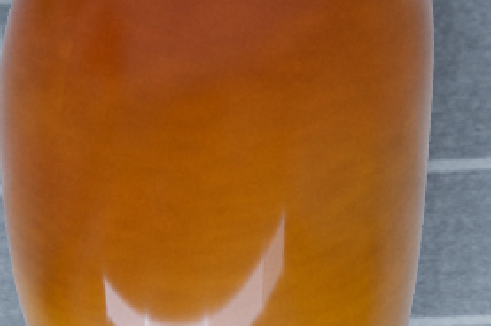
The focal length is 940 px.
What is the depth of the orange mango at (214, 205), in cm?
12.5
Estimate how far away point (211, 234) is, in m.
0.11
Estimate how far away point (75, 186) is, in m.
0.11
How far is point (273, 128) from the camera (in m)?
0.11
